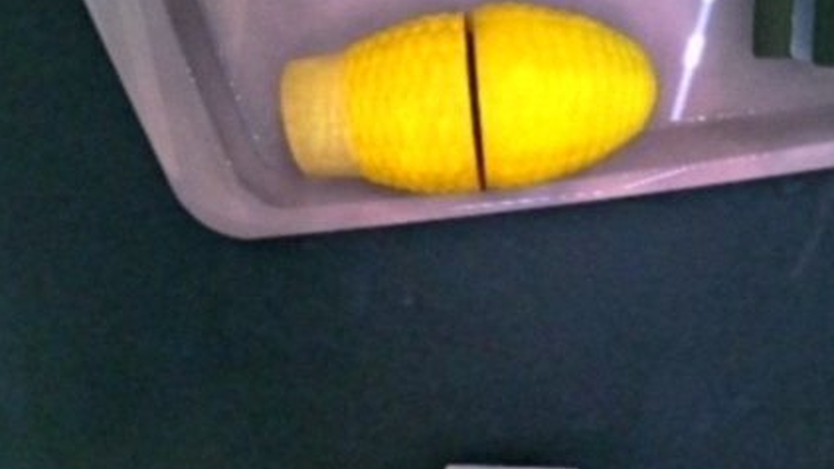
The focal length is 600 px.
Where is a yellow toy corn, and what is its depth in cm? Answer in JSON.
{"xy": [408, 101], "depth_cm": 11.6}
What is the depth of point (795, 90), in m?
0.15
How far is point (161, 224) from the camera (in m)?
0.16
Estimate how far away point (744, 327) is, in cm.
17.8
